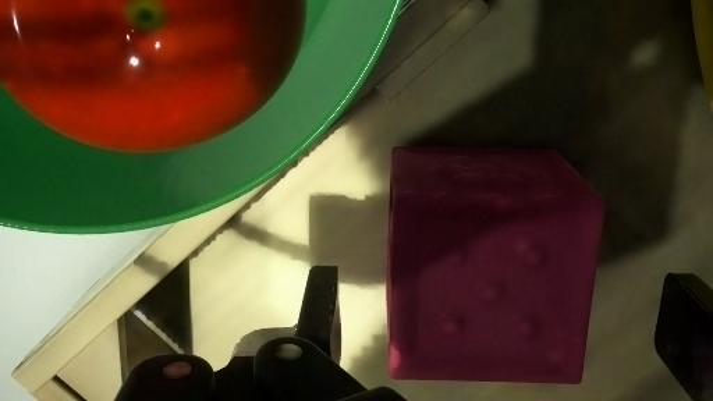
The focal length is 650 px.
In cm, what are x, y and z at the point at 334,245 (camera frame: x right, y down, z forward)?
(-0.7, 1.6, 22.5)

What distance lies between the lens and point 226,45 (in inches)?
5.36

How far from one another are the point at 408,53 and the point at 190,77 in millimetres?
52

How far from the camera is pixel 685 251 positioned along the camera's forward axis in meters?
0.223

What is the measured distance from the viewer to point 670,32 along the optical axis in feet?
0.658

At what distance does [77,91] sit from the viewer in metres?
0.135

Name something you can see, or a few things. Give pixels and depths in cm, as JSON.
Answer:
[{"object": "pink block", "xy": [522, 223], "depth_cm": 17.1}]

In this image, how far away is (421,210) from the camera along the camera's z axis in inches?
6.62

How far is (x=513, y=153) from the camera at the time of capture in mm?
213

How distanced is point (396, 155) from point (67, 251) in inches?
4.90

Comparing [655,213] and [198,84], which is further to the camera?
[655,213]

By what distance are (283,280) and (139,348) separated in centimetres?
5.5

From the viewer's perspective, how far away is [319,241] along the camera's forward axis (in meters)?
0.225

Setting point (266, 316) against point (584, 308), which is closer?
point (584, 308)

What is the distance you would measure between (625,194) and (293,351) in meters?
0.147

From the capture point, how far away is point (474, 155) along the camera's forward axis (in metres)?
0.212

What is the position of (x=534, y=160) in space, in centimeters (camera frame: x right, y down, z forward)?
(5.6, -1.3, 20.7)

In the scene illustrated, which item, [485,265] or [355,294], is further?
[355,294]
